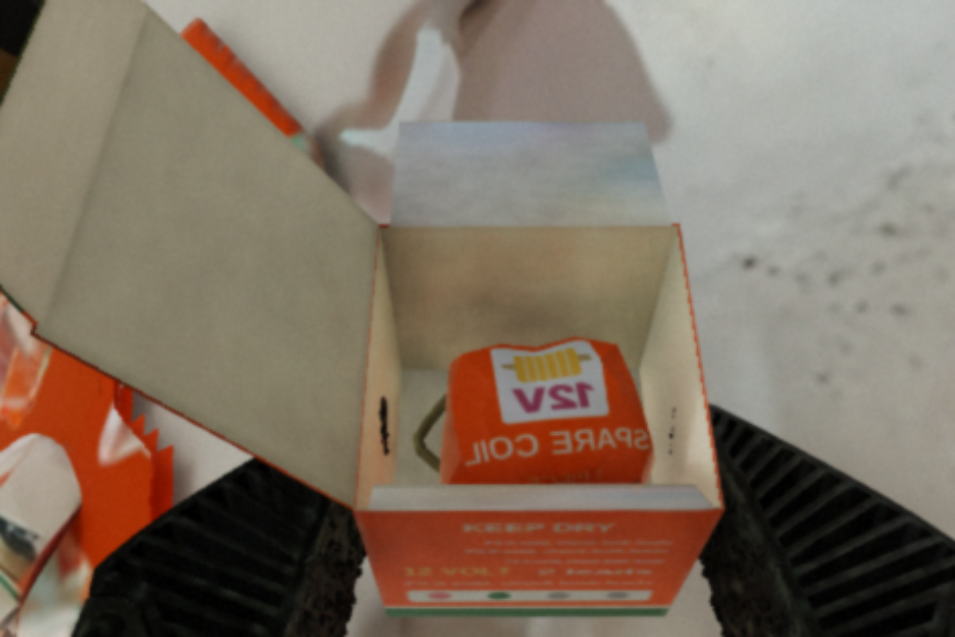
In the gripper's forward direction, the gap from the tips to the half folded carton located at <15, 530> measures 13.5 cm.
Compared with the fingertips, the half folded carton located at <15, 530> sits off to the side by 20.2 cm to the left.
